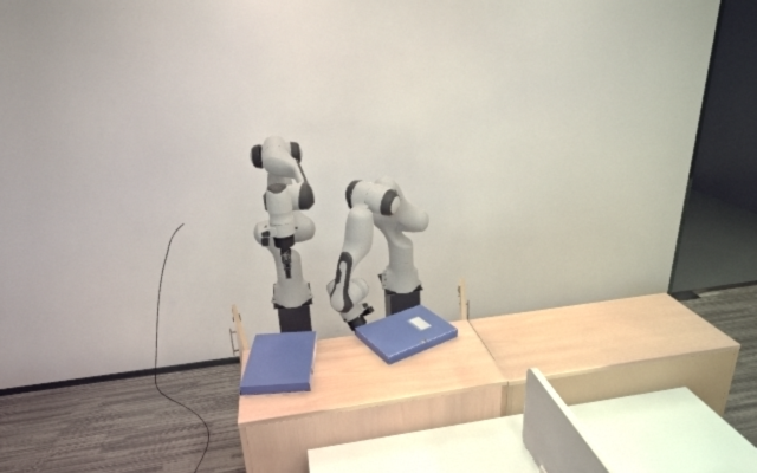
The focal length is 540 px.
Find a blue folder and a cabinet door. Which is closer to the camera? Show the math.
Blue folder: pixel (269, 356), depth ≈ 194.9 cm
Cabinet door: pixel (239, 330), depth ≈ 223.4 cm
Depths: 194.9 < 223.4
Answer: blue folder
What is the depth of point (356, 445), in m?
1.780
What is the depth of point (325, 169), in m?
3.147
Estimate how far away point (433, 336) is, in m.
2.031
